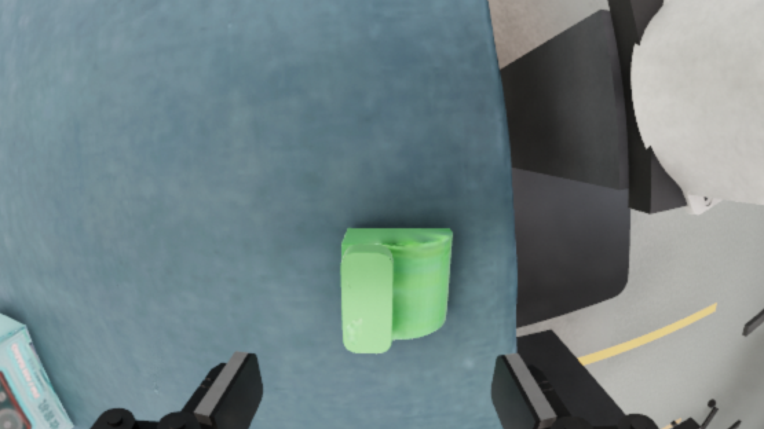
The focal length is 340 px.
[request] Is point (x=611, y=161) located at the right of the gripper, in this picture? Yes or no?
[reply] yes
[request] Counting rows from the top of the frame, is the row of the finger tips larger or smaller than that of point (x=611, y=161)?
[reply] larger
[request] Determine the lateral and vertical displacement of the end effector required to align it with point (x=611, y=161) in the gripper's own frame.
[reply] 0.180 m right; 0.071 m up
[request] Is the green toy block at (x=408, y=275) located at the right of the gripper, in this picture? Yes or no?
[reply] yes
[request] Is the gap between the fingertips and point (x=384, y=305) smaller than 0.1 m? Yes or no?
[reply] yes
